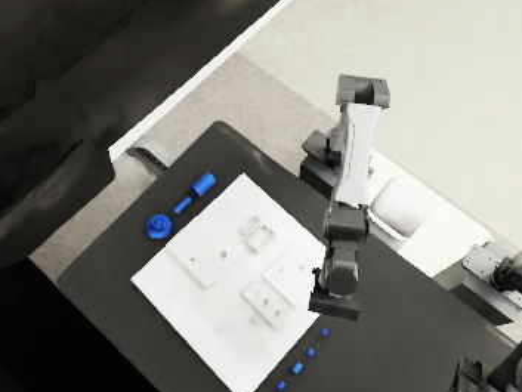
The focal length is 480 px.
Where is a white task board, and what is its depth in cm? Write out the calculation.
Location: (252, 278)
Endpoints: (187, 341), (302, 226)
Apparent size = √((302 − 187)² + (341 − 226)²) = 163 px
True size ≈ 38.4 cm
Distance = focal length × true size / apparent size = 480 × 38.4 / 163 = 113.1 cm
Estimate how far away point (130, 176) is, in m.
2.296
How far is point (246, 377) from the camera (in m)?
1.061
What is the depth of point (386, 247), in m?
1.196
